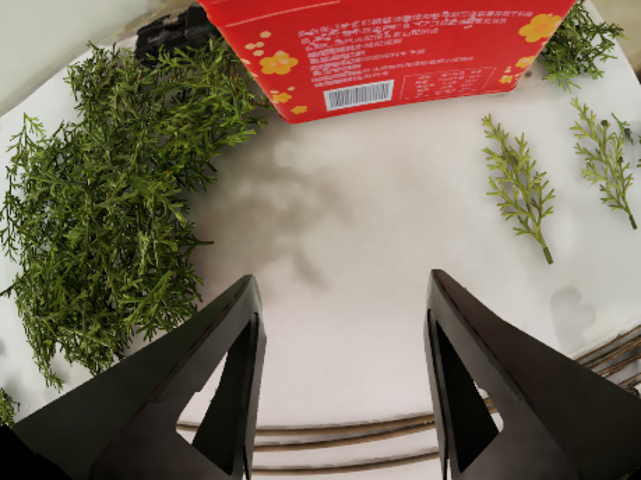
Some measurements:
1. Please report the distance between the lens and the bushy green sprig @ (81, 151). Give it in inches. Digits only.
8.2
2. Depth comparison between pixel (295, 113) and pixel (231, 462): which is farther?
pixel (295, 113)
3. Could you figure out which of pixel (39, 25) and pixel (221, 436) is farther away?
pixel (39, 25)
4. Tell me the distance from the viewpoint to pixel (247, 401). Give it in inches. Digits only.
3.4
